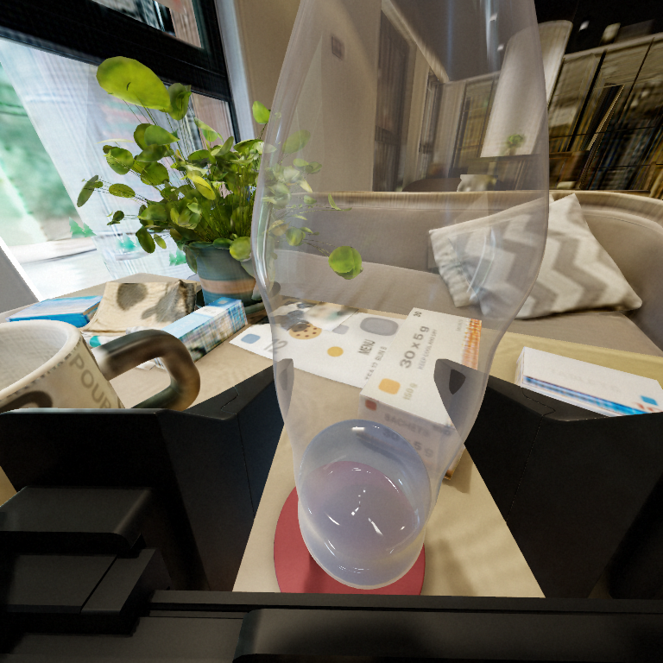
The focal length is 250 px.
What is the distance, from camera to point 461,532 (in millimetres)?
153

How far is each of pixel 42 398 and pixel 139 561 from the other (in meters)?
0.101

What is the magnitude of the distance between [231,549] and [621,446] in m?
0.084

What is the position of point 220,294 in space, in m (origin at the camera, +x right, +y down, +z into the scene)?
(-0.179, -0.059, 0.396)

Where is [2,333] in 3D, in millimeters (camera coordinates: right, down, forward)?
(-171, 1, 128)

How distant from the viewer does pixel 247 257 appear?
35.3 cm

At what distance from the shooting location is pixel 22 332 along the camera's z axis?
0.130m

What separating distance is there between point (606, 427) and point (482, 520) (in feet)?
0.523

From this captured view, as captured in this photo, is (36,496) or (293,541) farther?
(293,541)

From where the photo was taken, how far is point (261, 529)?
15.7 cm

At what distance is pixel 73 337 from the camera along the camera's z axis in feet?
0.377

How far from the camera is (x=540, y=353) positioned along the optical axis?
0.868 feet

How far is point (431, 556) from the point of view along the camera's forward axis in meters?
0.144

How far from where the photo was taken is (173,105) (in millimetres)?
349

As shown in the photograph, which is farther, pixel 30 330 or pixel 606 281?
pixel 606 281

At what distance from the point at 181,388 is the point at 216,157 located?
288 millimetres

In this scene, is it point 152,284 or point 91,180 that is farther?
point 152,284
